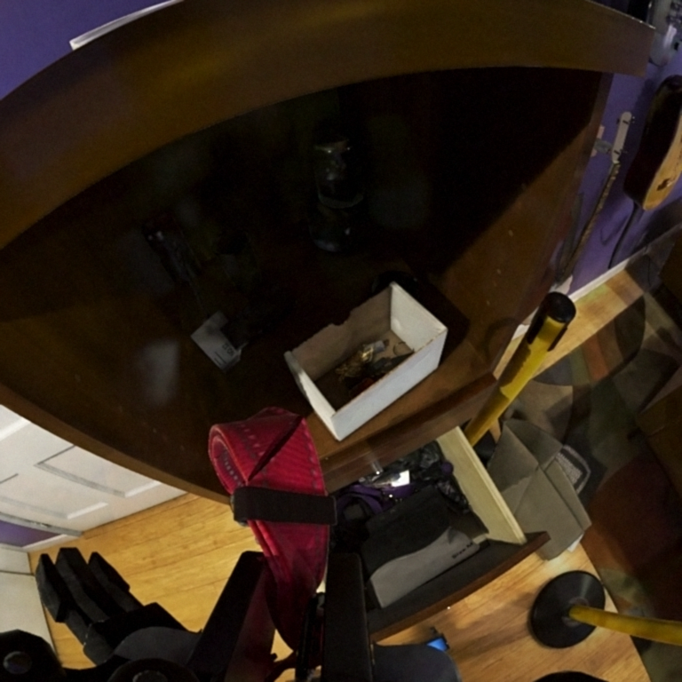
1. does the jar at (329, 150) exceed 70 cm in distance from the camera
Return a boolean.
False
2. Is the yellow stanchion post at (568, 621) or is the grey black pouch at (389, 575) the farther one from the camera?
yellow stanchion post
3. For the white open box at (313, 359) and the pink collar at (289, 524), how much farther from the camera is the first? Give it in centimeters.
30.9
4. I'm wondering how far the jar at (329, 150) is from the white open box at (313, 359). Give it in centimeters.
26.6
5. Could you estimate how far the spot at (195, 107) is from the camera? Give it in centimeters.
6.5
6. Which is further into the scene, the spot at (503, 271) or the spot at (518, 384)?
spot at (518, 384)
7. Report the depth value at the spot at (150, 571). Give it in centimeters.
121.1
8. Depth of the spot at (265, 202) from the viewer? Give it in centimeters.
52.2
